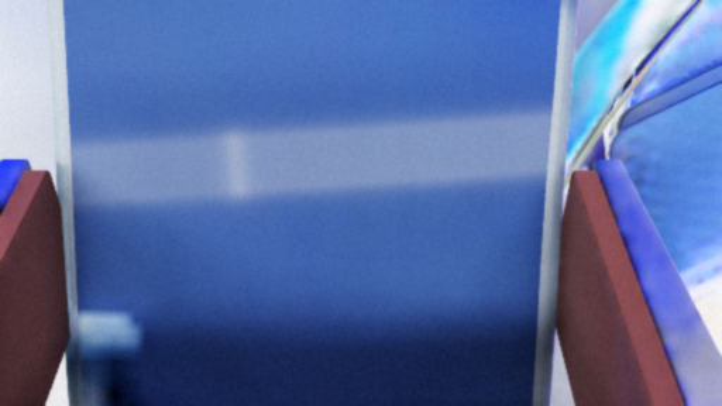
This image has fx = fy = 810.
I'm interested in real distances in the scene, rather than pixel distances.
Operator: Determine the distance from point 649,323 to point 79,199.
Robot: approx 2.9 in
Operator: how far apart point 291,240 and point 20,386
Robot: I get 1.5 in.
Operator: What's the distance to point 291,240 from the camera position?
Robot: About 4.3 in.
